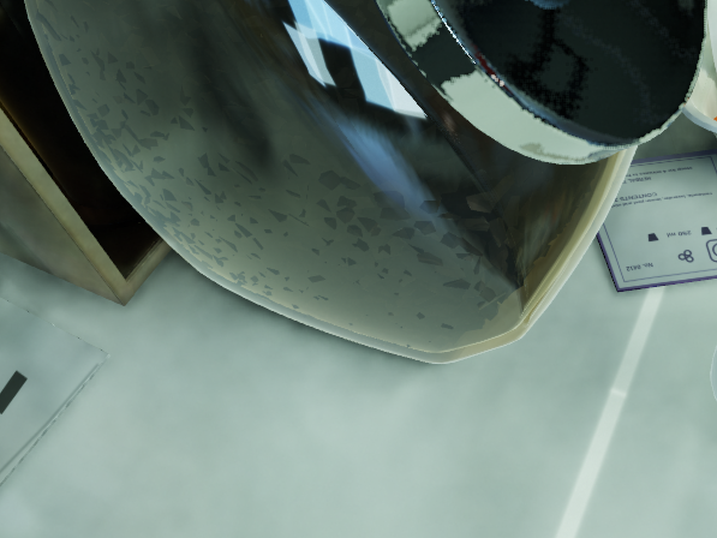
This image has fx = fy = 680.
Query: the depth at point 651,532?
1) 14.3 inches
2) 9.1 inches
Result: 2
Query: What's the range from the camera to point 705,239?
1) 11.6 inches
2) 17.5 inches
Result: 1
Query: Tell me the distance from the camera to point 167,465.
1) 10.8 inches
2) 19.1 inches
3) 3.5 inches
4) 6.1 inches
Result: 1
Query: Need to know the nearer one: point 430,380 or point 425,536.
1) point 430,380
2) point 425,536
Result: 2
